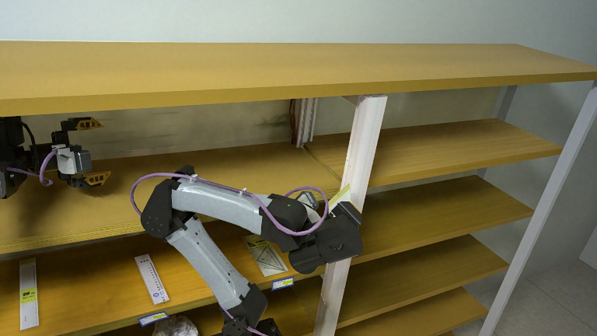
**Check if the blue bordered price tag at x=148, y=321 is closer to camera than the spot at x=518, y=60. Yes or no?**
yes

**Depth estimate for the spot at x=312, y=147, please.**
about 128 cm

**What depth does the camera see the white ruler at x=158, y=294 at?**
about 105 cm

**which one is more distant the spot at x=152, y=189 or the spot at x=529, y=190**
the spot at x=529, y=190

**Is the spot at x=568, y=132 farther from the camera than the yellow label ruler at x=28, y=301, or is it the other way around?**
the spot at x=568, y=132

